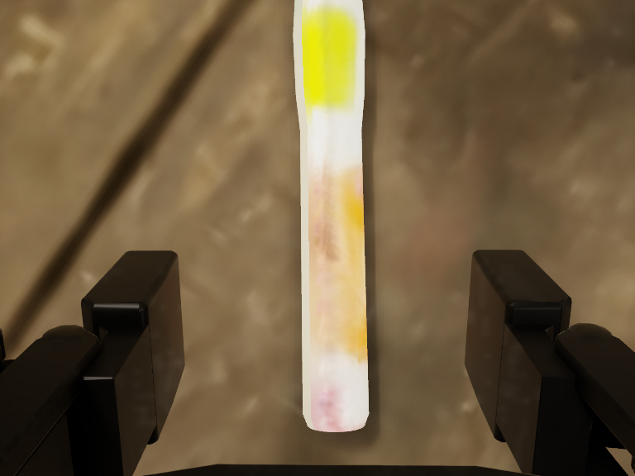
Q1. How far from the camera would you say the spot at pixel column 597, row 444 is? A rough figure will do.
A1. About 7 centimeters.

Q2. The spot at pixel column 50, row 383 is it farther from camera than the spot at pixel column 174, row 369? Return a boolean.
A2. False

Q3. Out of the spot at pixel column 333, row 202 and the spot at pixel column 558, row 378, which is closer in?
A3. That would be the spot at pixel column 558, row 378.

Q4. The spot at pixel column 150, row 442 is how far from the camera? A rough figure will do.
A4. 8 centimeters from the camera.

